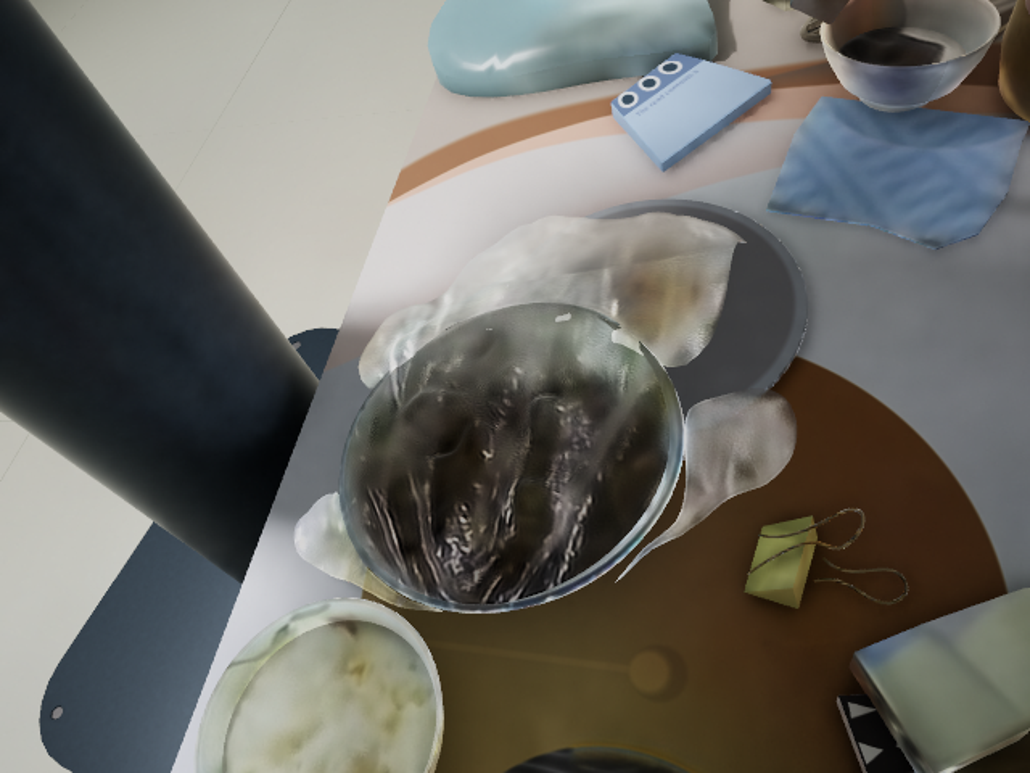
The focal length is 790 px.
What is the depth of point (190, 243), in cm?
43.4
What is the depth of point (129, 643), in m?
0.787
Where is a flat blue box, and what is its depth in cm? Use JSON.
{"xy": [657, 119], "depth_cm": 57.6}
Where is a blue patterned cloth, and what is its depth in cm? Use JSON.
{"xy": [853, 157], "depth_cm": 52.3}
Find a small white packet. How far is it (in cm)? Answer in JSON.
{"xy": [853, 709], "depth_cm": 33.1}
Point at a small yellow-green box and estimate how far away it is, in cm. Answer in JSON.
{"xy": [776, 578], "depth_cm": 36.4}
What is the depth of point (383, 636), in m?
0.370
